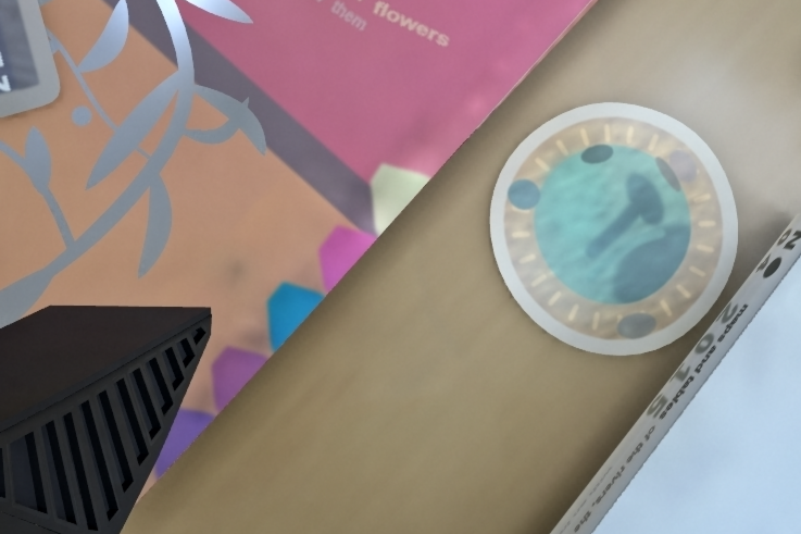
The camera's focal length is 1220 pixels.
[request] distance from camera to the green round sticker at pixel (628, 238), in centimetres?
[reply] 31.1
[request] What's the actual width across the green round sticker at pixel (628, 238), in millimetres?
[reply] 64
